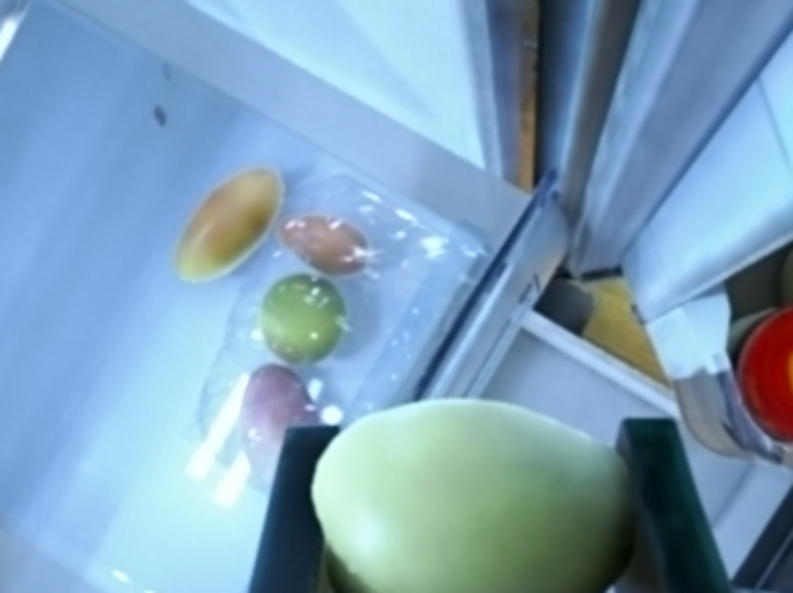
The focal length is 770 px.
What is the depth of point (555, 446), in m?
0.089
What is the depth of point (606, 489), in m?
0.090
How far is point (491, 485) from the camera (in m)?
0.084
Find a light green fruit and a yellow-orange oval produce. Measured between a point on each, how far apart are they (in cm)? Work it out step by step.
Light green fruit: at (420, 543), depth ≈ 8.2 cm
Yellow-orange oval produce: at (235, 222), depth ≈ 47.6 cm
Gap across the image ≈ 17.7 cm
Depth gap = 47.6 − 8.2 = 39.4 cm
Distance = √(gap across the image² + depth gap²) = √(17.7² + 39.4²) = 43.2 cm
